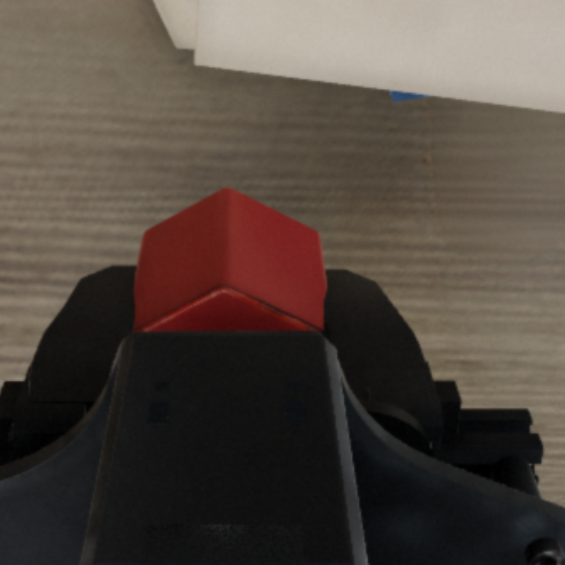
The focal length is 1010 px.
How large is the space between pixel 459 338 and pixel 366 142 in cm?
7.0

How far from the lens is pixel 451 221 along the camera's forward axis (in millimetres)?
288

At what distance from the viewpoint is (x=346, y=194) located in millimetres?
282

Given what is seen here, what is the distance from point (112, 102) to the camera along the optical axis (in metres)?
0.266

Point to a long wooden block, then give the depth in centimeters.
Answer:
(378, 17), 21.8 centimeters

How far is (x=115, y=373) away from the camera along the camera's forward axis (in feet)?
0.441

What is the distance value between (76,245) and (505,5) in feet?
0.452

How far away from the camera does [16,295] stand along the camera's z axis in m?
0.294

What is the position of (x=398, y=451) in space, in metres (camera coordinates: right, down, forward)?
(0.016, 0.023, 0.143)

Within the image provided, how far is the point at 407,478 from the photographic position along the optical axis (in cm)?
14.5

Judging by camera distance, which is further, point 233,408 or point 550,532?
point 550,532

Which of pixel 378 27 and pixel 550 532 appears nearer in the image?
pixel 550 532

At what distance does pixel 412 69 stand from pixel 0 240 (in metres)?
0.130

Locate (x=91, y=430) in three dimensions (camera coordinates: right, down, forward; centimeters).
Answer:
(-2.6, 2.0, 13.9)

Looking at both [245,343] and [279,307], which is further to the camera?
[279,307]

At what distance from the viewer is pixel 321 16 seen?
21.9 centimetres

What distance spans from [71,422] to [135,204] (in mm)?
132

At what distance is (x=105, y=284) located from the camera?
0.193 meters
